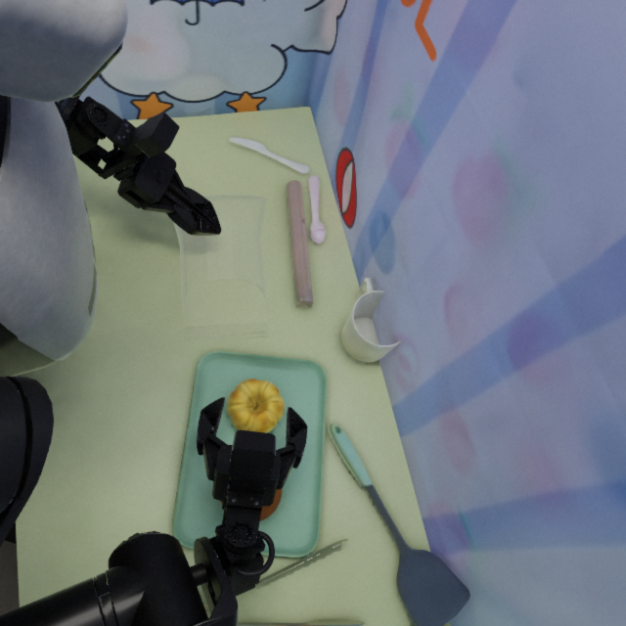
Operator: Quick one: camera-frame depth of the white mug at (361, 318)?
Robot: About 98.8 cm.
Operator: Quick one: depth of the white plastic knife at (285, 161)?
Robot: About 108.9 cm.
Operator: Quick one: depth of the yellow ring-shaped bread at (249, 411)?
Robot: About 84.8 cm.
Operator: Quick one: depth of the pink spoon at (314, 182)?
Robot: About 108.2 cm.
